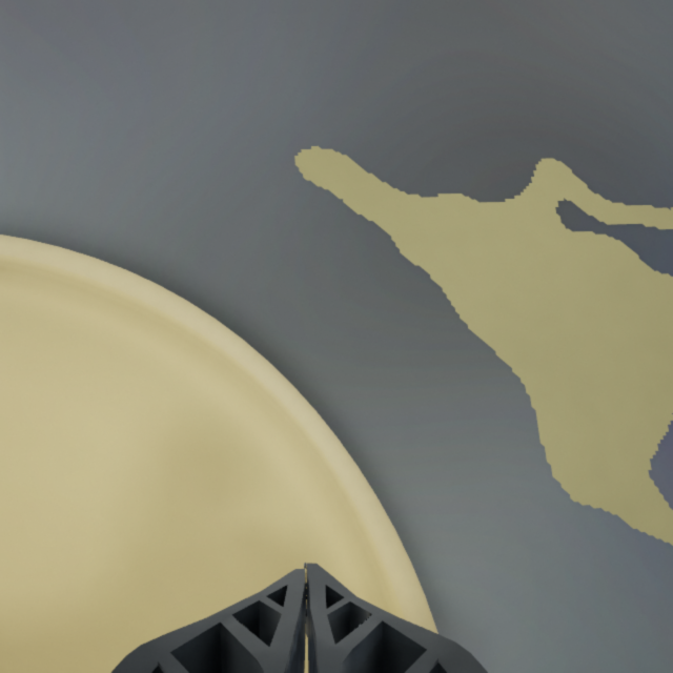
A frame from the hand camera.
Please determine how far apart pixel [288, 645] and pixel [284, 396] are. In inches, please. Reply in plain English.

Looks like 6.7 in.

Please determine how far apart pixel [403, 612] and pixel [166, 299] are. In inches, please. Reply in plain English.

Looks like 4.8 in.

Please determine how far apart pixel [188, 637] and pixel [161, 310] are. In inches, please. Reply in plain English.

Looks like 7.0 in.

I need to know which of pixel [188, 637] and pixel [284, 396] is farther from the camera. Reply in plain English.

Pixel [284, 396], I'd say.

